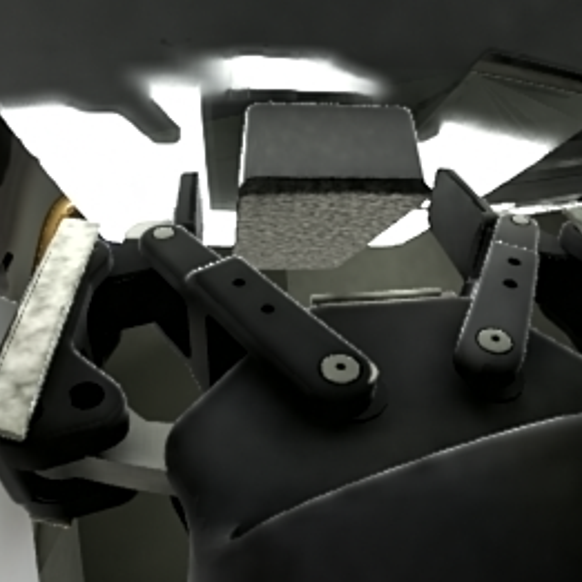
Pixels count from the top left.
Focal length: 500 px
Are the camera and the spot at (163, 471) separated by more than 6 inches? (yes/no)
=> No.
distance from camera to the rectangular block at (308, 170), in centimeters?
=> 12.8 centimeters.
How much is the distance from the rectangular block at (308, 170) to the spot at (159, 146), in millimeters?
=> 62 millimeters.
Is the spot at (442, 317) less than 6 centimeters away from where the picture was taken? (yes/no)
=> No.
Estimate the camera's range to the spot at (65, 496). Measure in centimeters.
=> 7.7 centimeters.
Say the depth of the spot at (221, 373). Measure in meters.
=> 0.109 meters.
